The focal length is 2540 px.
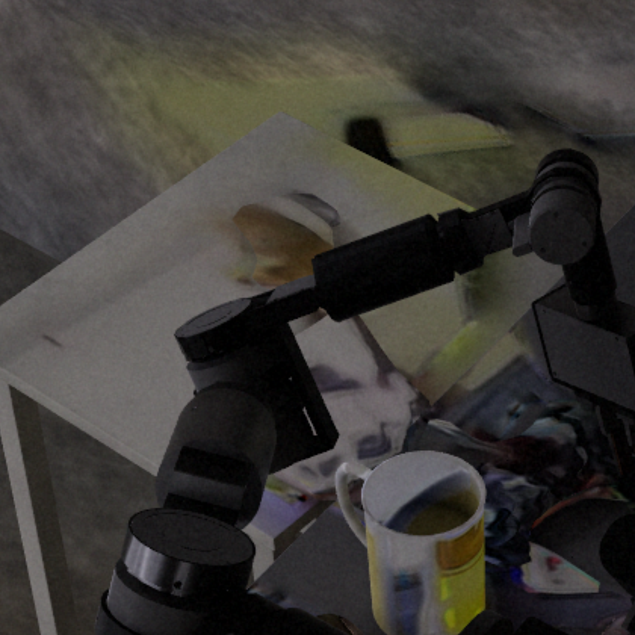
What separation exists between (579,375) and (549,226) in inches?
9.03

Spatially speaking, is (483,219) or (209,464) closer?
(209,464)

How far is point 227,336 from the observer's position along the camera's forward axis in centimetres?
222.7

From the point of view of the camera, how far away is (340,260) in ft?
7.213

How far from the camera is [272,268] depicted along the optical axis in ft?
9.437

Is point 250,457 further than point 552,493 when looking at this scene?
No

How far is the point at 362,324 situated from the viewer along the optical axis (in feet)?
9.026

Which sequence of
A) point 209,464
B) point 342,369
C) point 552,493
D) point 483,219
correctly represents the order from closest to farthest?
point 209,464, point 483,219, point 552,493, point 342,369

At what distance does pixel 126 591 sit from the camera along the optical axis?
1.871 meters

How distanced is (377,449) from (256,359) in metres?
0.396

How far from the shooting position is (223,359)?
7.360 ft

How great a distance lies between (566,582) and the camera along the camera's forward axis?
8.058ft

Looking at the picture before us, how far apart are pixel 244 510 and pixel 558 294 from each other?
1.413 ft

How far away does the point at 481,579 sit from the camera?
2.400 m

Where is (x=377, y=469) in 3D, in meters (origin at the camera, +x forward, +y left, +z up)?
(2.380, -0.056, -0.142)

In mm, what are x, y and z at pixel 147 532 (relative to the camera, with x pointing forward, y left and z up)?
(1880, 126, -159)

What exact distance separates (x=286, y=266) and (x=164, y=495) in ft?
2.857

